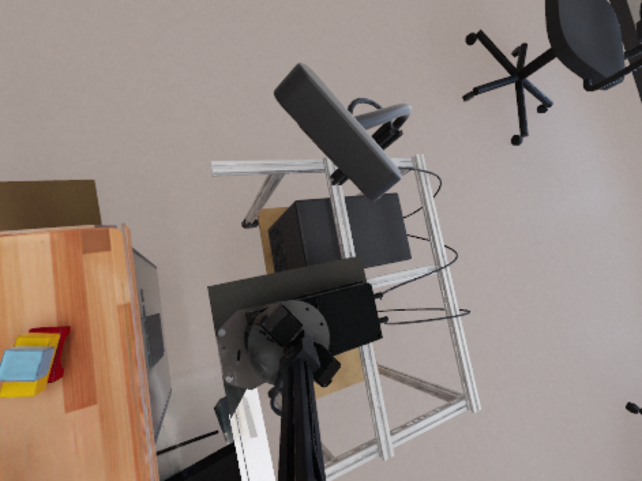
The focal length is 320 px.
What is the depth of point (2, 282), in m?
0.385
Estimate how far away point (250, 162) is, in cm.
55.3
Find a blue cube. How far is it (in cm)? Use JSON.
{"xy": [21, 363], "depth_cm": 31.8}
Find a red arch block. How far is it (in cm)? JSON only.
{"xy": [52, 378], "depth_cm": 36.8}
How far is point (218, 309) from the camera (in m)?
0.462
